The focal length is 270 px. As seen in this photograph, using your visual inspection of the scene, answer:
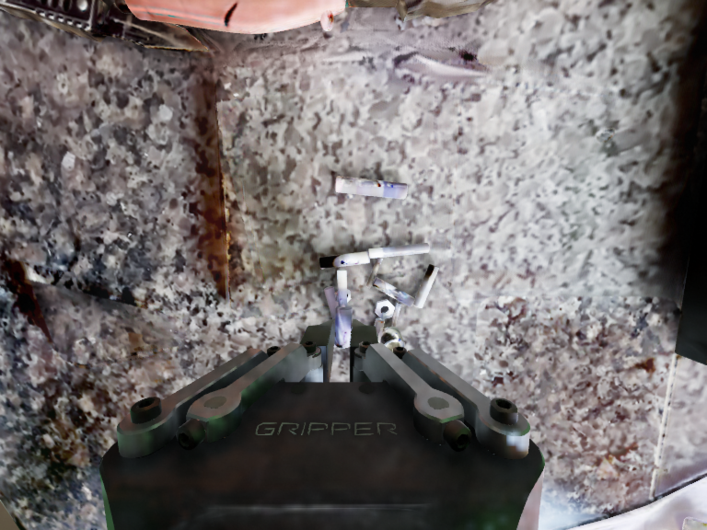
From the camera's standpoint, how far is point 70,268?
0.18 meters

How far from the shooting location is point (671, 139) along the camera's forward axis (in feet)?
0.57

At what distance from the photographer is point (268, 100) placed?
0.550ft

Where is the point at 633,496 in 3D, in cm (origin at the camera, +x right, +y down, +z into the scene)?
(21.7, 17.9, 20.7)

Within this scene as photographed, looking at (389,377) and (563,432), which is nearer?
(389,377)

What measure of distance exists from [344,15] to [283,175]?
0.10m

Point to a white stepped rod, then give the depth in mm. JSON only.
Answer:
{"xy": [417, 249], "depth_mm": 173}

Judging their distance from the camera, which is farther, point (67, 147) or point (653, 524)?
point (653, 524)

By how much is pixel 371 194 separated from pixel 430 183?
0.04m

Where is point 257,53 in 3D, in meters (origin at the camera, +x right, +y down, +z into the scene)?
(-0.059, -0.129, 0.164)

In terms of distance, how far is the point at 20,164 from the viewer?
17.1cm

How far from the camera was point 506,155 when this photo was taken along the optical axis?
17.3 cm

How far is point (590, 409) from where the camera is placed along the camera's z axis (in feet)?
0.65

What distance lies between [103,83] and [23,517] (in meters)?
0.32

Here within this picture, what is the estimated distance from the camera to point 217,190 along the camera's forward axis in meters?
0.17

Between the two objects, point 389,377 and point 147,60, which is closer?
point 389,377

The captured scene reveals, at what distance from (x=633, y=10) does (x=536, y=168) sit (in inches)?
4.19

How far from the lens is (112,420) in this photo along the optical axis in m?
0.19
